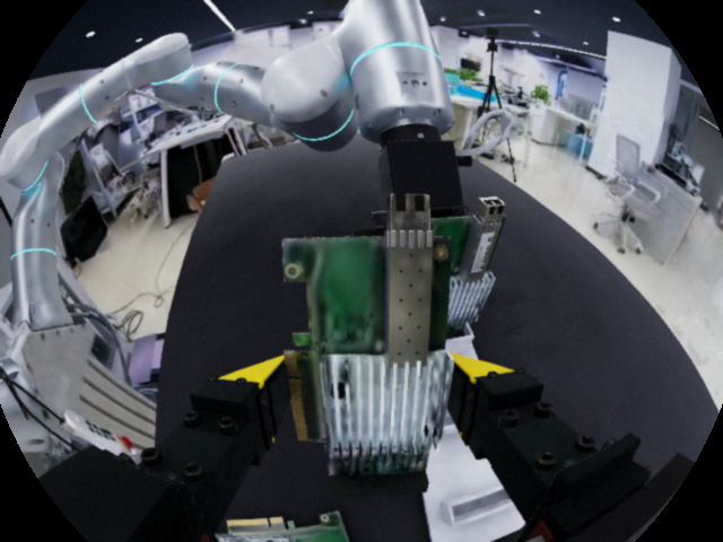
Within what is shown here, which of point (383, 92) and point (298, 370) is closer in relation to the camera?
point (298, 370)

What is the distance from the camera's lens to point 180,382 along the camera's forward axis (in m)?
0.221

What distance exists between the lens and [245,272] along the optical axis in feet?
1.123

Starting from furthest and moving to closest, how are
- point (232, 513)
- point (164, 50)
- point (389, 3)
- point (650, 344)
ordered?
point (164, 50) > point (650, 344) > point (389, 3) > point (232, 513)

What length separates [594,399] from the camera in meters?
0.180

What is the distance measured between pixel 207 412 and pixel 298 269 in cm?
5.9

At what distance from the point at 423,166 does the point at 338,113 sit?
5.80 inches

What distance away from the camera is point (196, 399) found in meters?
0.062

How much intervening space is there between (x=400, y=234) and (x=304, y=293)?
0.245 meters

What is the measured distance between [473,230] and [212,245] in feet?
1.314

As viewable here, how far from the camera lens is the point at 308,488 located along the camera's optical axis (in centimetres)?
15.7

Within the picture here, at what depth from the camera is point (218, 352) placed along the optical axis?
25.1cm

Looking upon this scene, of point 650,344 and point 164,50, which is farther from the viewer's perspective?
point 164,50

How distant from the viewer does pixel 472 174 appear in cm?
56.1

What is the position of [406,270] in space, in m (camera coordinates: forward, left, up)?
(0.086, -0.015, 0.000)

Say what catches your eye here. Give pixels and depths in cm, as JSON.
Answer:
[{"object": "silver optical module", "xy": [494, 212], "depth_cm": 13.2}, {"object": "network port card", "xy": [357, 350], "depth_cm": 10.1}]

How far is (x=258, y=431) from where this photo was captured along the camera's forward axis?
68mm

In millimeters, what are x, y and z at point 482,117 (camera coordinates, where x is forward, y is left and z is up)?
(219, -123, 155)
